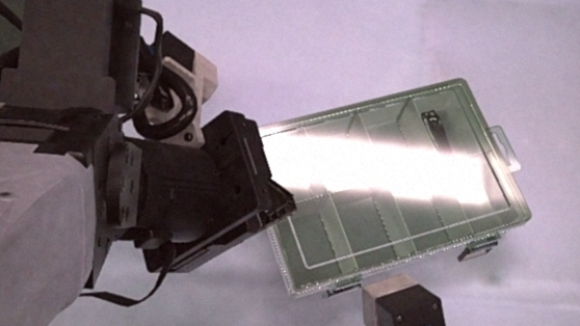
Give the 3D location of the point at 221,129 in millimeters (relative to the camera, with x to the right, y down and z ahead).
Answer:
(-40, -20, 394)

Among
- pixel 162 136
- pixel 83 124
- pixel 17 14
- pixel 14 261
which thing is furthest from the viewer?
pixel 17 14

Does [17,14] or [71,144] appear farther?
[17,14]

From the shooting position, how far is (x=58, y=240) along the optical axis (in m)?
0.208

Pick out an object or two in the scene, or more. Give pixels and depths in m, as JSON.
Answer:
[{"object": "plastic organizer box", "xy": [389, 172], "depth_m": 0.529}]

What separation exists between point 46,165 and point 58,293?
41 millimetres

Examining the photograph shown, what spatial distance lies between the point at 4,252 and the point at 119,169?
0.293ft

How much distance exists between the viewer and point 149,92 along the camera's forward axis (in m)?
0.355

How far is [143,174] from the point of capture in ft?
1.153

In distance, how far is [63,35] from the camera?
306 mm

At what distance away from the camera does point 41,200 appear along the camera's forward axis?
0.198m

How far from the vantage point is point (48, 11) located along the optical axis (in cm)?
30.6

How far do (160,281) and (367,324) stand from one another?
4.95 inches

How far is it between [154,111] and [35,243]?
0.231 meters

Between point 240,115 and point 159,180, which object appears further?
point 240,115

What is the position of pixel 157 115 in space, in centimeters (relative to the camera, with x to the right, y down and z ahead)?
(-8.1, -2.9, 41.7)

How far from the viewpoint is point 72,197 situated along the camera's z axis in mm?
215

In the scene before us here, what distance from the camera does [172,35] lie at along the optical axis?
448mm
